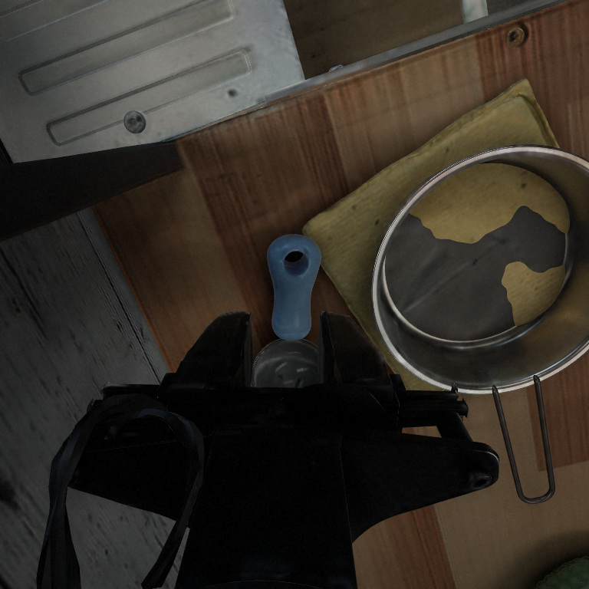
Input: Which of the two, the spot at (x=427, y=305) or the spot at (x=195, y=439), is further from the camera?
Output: The farther one is the spot at (x=427, y=305).
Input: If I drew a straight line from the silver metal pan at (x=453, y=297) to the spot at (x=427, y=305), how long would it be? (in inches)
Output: Best guess: 0.5 in.
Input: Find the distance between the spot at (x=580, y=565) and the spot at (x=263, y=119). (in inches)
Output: Approximately 11.5 in.
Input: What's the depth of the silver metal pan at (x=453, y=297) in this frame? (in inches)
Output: That's 7.7 in.
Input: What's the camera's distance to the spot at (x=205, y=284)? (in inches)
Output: Roughly 7.9 in.
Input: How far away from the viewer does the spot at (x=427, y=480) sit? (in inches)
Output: Depth: 4.0 in.
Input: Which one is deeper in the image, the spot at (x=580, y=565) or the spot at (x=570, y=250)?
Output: The spot at (x=580, y=565) lies farther out.
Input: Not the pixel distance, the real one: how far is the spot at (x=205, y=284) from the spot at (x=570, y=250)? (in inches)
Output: About 6.3 in.
